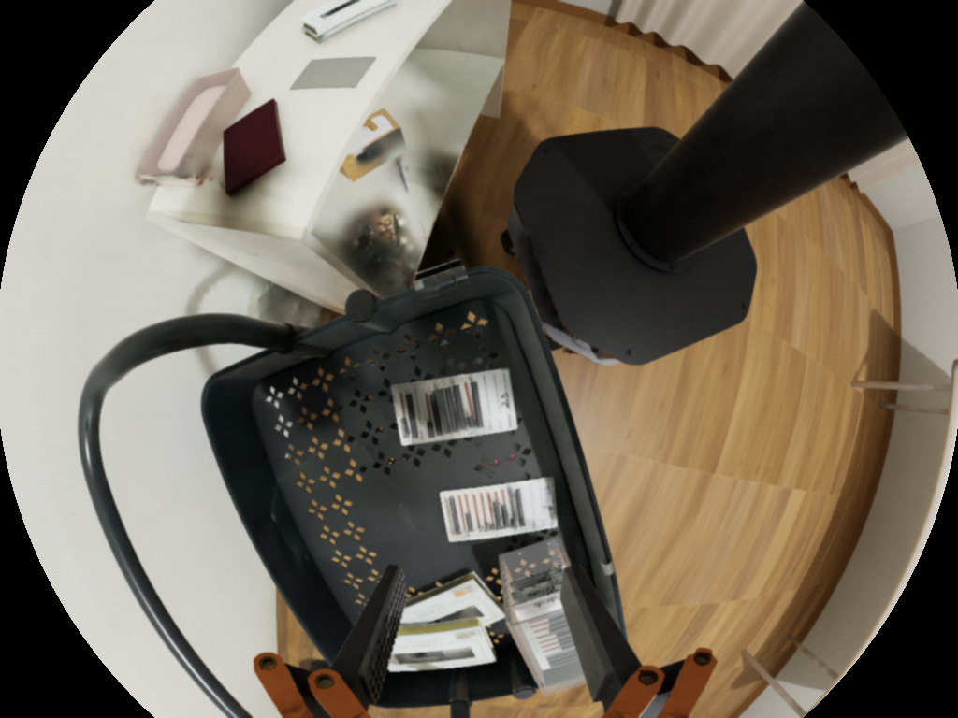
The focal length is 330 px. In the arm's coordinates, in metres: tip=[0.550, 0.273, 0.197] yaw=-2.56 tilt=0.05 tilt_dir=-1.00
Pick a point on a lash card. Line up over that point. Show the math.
Lash card: at (471, 521)
Where the gripper would land: (481, 482)
Offset right in the picture ≈ -0.010 m
Offset up in the picture ≈ -0.037 m
Picture right, in the arm's axes = (cos(yaw), sin(yaw)) = (cos(-2.56), sin(-2.56)) = (-0.836, -0.549)
Picture up, in the arm's axes = (-sin(yaw), cos(yaw)) = (0.549, -0.836)
Move = offset right · picture right + offset up · picture up = -0.010 · (-0.836, -0.549) + (-0.037) · (0.549, -0.836) = (-0.012, 0.036) m
Goal = tip + move = (0.550, 0.273) + (-0.012, 0.036) = (0.538, 0.309) m
Distance to move = √((-0.012)² + 0.036²) = 0.038 m
Lined up to begin with (within 0.02 m)? 0.038 ≥ 0.02, so no
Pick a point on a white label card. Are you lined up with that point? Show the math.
White label card: at (448, 415)
Where the gripper would land: (481, 482)
Offset right in the picture ≈ -0.027 m
Offset up in the picture ≈ 0.059 m
Picture right, in the arm's axes = (cos(yaw), sin(yaw)) = (cos(-2.56), sin(-2.56)) = (-0.836, -0.549)
Picture up, in the arm's axes = (-sin(yaw), cos(yaw)) = (0.549, -0.836)
Move = offset right · picture right + offset up · picture up = -0.027 · (-0.836, -0.549) + 0.059 · (0.549, -0.836) = (0.055, -0.035) m
Goal = tip + move = (0.550, 0.273) + (0.055, -0.035) = (0.605, 0.238) m
Distance to move = √(0.055² + (-0.035)²) = 0.065 m
Lined up (within 0.02 m)? 0.065 ≥ 0.02, so no
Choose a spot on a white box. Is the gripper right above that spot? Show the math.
White box: at (476, 641)
Where the gripper would land: (481, 482)
Offset right in the picture ≈ -0.005 m
Offset up in the picture ≈ -0.166 m
Picture right, in the arm's axes = (cos(yaw), sin(yaw)) = (cos(-2.56), sin(-2.56)) = (-0.836, -0.549)
Picture up, in the arm's axes = (-sin(yaw), cos(yaw)) = (0.549, -0.836)
Move = offset right · picture right + offset up · picture up = -0.005 · (-0.836, -0.549) + (-0.166) · (0.549, -0.836) = (-0.087, 0.142) m
Goal = tip + move = (0.550, 0.273) + (-0.087, 0.142) = (0.463, 0.415) m
Distance to move = √((-0.087)² + 0.142²) = 0.167 m
Lined up (within 0.02 m)? 0.167 ≥ 0.02, so no
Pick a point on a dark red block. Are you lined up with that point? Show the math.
Dark red block: at (254, 152)
Where the gripper would land: (481, 482)
Offset right in the picture ≈ -0.227 m
Offset up in the picture ≈ 0.311 m
Picture right, in the arm's axes = (cos(yaw), sin(yaw)) = (cos(-2.56), sin(-2.56)) = (-0.836, -0.549)
Picture up, in the arm's axes = (-sin(yaw), cos(yaw)) = (0.549, -0.836)
Move = offset right · picture right + offset up · picture up = -0.227 · (-0.836, -0.549) + 0.311 · (0.549, -0.836) = (0.361, -0.135) m
Goal = tip + move = (0.550, 0.273) + (0.361, -0.135) = (0.911, 0.138) m
Distance to move = √(0.361² + (-0.135)²) = 0.385 m
Lined up (within 0.02 m)? 0.385 ≥ 0.02, so no
